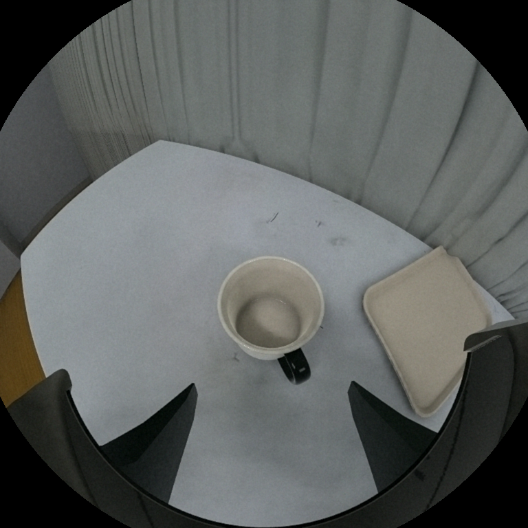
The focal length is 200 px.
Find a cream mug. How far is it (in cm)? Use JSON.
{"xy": [288, 311], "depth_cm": 21.1}
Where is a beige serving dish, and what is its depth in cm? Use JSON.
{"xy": [430, 353], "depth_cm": 17.8}
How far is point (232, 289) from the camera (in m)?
0.16
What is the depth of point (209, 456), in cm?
12.8
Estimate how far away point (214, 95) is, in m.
0.31
